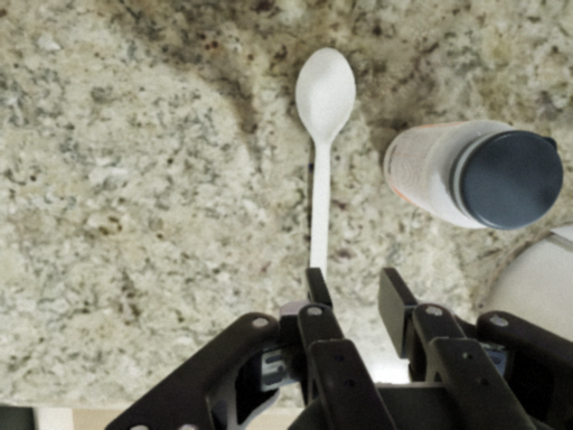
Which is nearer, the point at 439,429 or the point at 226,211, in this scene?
the point at 439,429

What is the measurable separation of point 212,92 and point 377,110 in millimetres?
109

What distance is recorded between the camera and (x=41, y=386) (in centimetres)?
28.2

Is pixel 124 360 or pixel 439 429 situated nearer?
pixel 439 429

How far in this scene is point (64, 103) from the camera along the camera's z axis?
0.241 meters

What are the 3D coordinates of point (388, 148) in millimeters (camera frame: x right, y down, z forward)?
(67, -44, 241)

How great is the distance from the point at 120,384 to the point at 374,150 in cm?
25.7

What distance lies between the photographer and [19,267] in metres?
0.263

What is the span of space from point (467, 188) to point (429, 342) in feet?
0.227

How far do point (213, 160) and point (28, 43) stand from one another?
0.136 m

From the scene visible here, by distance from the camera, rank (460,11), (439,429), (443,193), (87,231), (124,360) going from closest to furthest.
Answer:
(439,429) → (443,193) → (460,11) → (87,231) → (124,360)

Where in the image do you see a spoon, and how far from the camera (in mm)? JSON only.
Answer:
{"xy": [325, 76], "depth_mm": 232}

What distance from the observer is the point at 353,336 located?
0.274m

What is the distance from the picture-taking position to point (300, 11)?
230 mm

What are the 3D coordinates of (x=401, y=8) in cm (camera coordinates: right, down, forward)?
(7.1, -12.9, 22.9)

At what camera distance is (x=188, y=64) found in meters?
0.236

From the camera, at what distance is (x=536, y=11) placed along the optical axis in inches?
9.04

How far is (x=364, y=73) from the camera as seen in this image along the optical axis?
23.7cm
